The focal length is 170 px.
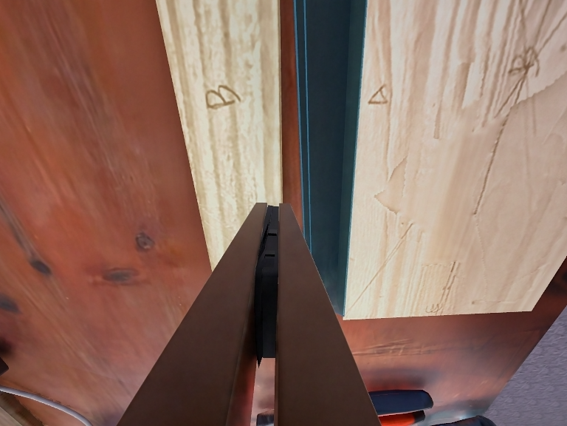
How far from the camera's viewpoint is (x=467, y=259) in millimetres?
114

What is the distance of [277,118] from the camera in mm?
81

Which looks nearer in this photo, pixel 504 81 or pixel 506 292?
pixel 504 81

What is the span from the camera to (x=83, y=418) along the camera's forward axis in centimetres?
23.3

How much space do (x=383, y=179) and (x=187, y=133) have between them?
0.340 feet

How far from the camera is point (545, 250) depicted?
4.36 inches

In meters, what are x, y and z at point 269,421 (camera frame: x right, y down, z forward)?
(-0.016, 0.250, 0.208)

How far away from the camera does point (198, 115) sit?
8.1 centimetres

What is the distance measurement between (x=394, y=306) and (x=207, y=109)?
17.4cm

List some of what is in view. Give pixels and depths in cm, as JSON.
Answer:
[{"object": "white cable", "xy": [71, 413], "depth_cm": 22.8}]

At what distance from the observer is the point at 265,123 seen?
8.2 cm

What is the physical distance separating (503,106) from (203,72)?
138 mm

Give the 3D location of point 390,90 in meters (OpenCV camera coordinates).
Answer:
(0.049, -0.056, 0.079)

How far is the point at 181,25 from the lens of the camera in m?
0.069

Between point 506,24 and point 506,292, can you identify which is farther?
point 506,292

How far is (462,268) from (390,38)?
141 mm

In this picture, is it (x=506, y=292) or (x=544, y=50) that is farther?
(x=506, y=292)

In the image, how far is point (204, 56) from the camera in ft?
0.239
